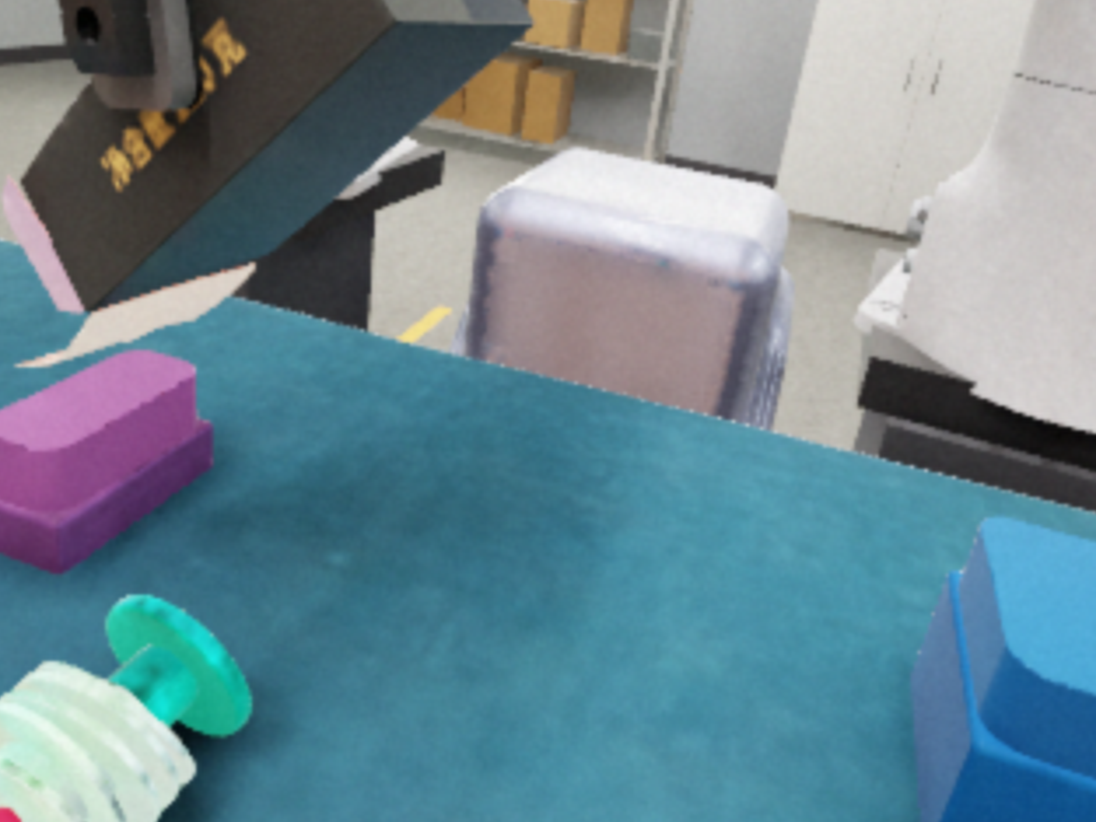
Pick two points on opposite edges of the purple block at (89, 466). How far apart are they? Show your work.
Physical size ≈ 4.9 cm
Edge pixels: (49, 385), (122, 531)
Size in pixels = sqrt((122 - 49)^2 + (531 - 385)^2) = 163 px
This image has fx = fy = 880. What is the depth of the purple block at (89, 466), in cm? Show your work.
Distance = focal length * physical size / size in pixels = 880 * 4.9 / 163 = 26.5 cm
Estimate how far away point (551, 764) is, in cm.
21.4
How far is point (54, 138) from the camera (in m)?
0.188
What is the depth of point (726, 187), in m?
0.685
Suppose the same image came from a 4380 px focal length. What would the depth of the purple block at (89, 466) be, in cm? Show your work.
Distance = focal length * physical size / size in pixels = 4380 * 4.9 / 163 = 131.7 cm
